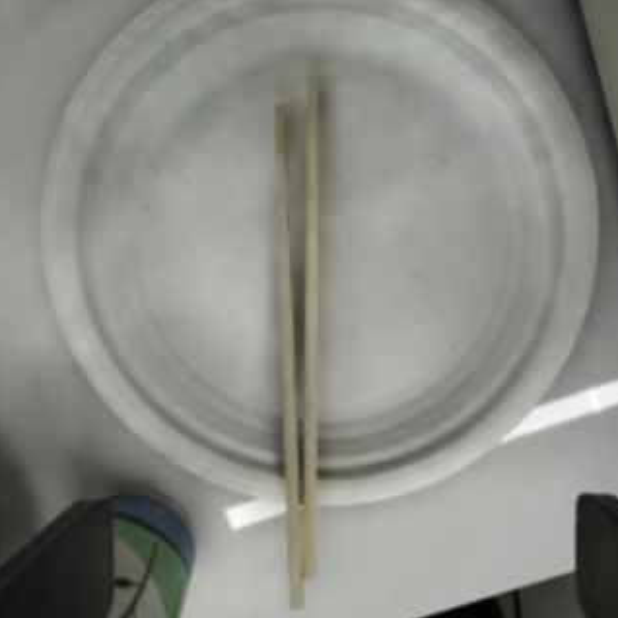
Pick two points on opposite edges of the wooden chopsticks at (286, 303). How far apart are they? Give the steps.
True size ≈ 21.4 cm
Edges: (281, 105), (296, 609)
Size in pixels = √((296 - 281)² + (609 - 105)²) = 504 px
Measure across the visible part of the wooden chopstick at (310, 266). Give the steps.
True size ≈ 21.1 cm
Edges: (309, 580), (312, 81)
Size in pixels = √((312 - 309)² + (580 - 81)²) = 499 px
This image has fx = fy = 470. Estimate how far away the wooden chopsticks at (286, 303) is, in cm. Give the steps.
Depth = focal length × true size / size in pixels = 470 × 21.4 / 504 = 20.0 cm
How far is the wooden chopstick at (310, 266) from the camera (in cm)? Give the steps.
Depth = focal length × true size / size in pixels = 470 × 21.1 / 499 = 19.9 cm
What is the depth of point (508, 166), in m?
0.198
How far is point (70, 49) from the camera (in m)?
0.199
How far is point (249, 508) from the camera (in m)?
0.232
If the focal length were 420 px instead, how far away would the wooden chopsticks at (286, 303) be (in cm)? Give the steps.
Depth = focal length × true size / size in pixels = 420 × 21.4 / 504 = 17.8 cm
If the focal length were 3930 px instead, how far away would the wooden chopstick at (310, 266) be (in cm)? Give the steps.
Depth = focal length × true size / size in pixels = 3930 × 21.1 / 499 = 166.2 cm
